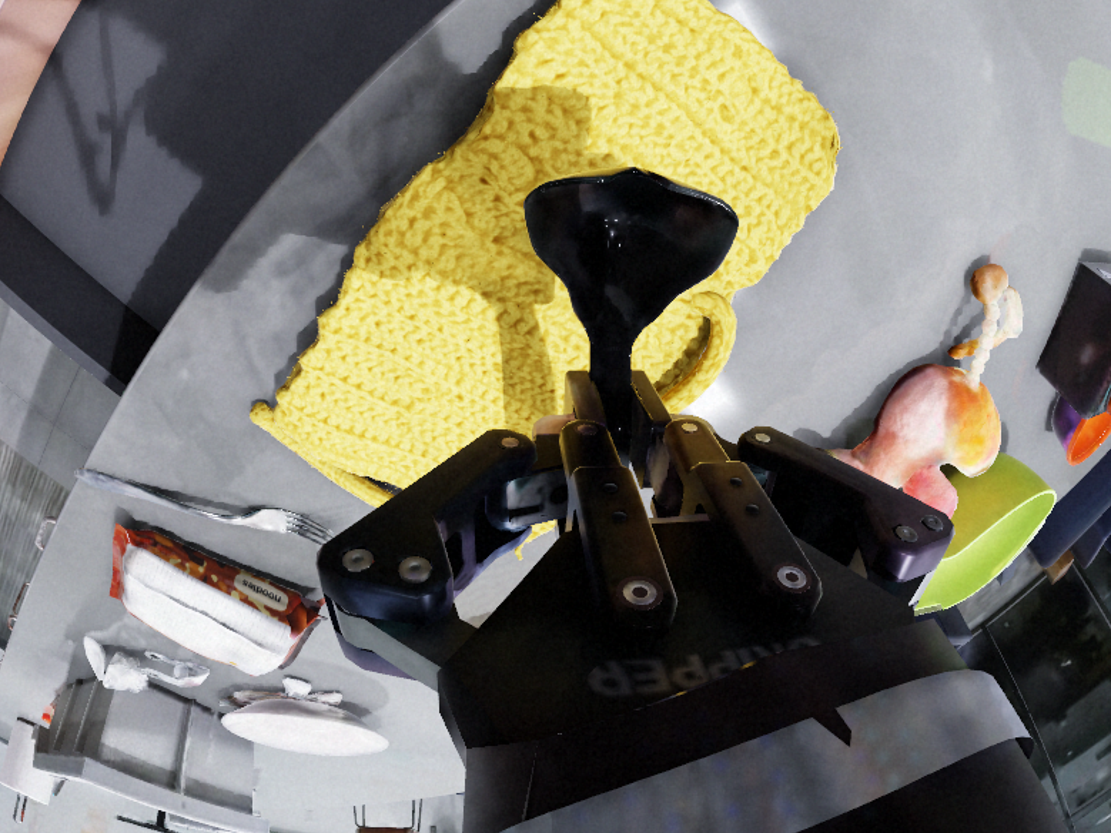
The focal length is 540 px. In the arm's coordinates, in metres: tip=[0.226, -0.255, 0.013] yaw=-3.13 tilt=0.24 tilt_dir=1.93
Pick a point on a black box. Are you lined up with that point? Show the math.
Black box: pixel (1103, 313)
Going straight down, the gripper lands at: (566, 299)
Offset right in the picture: about 0.446 m
Offset up in the picture: about 0.012 m, after correcting for the viewing angle (in raw pixels, the point is below the landing spot)
Picture right, in the arm's axes = (cos(yaw), sin(yaw)) = (cos(-3.13), sin(-3.13)) = (-1.000, -0.012)
Picture up, in the arm's axes = (-sin(yaw), cos(yaw)) = (0.012, -1.000)
Move = offset right * picture right + offset up * picture up = 0.446 * (-1.000, -0.012) + 0.012 * (0.012, -1.000) = (-0.446, -0.017) m
Goal = tip + move = (0.226, -0.255) + (-0.446, -0.017) = (-0.220, -0.272) m
Length of the move = sqrt((-0.446)^2 + (-0.017)^2) = 0.446 m
Lined up (within 0.02 m)? 0.446 >= 0.02, so no
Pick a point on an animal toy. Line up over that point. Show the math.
Animal toy: pixel (917, 404)
Going straight down, the gripper lands at: (566, 299)
Offset right in the picture: about 0.239 m
Offset up in the picture: about -0.069 m
Picture right, in the arm's axes = (cos(yaw), sin(yaw)) = (cos(-3.13), sin(-3.13)) = (-1.000, -0.012)
Picture up, in the arm's axes = (-sin(yaw), cos(yaw)) = (0.012, -1.000)
Move = offset right * picture right + offset up * picture up = 0.239 * (-1.000, -0.012) + (-0.069) * (0.012, -1.000) = (-0.240, 0.066) m
Goal = tip + move = (0.226, -0.255) + (-0.240, 0.066) = (-0.014, -0.189) m
Length of the move = sqrt((-0.240)^2 + 0.066^2) = 0.249 m
Lined up already (within 0.02 m)? 0.249 >= 0.02, so no
